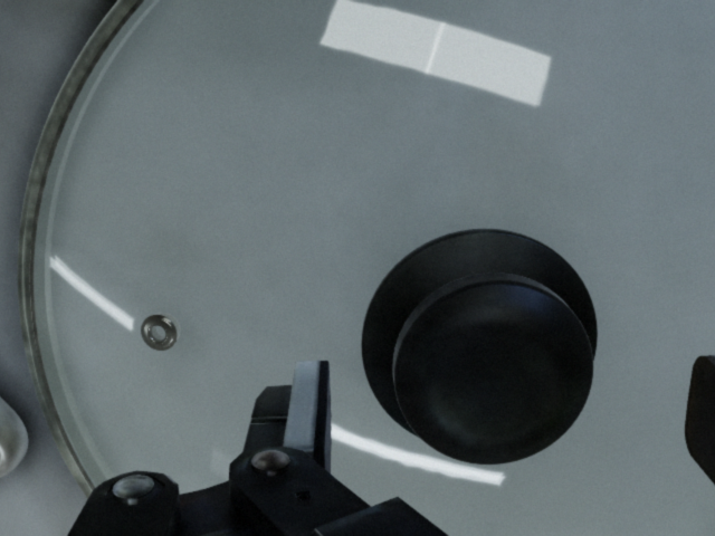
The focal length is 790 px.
- less depth (the spot at (373, 362) vs the spot at (359, 523)): spot at (359, 523)
- true distance the spot at (474, 256) to the spot at (553, 433) (cm): 4.5
- camera range to the spot at (553, 433) (cm): 18.4
- the spot at (343, 527) distance from viewpoint (cm): 9.1
- dist the spot at (85, 15) to the spot at (359, 523) (cm): 16.8
